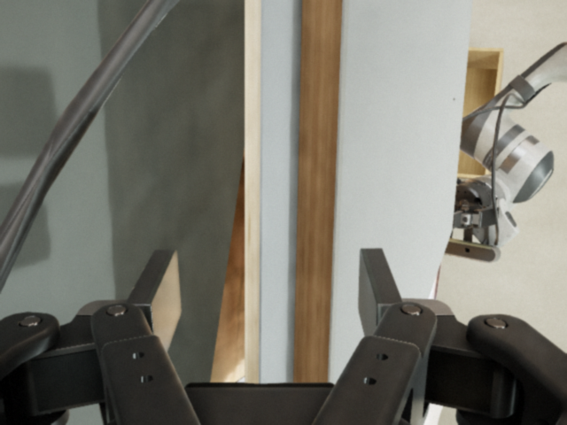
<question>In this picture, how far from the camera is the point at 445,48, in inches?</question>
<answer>about 20.9 in</answer>
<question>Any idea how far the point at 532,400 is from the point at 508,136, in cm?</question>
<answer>about 106.3 cm</answer>
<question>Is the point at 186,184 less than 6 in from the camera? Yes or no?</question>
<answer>no</answer>
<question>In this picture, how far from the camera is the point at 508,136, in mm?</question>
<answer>about 1110 mm</answer>
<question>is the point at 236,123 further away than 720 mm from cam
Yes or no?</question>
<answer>no</answer>
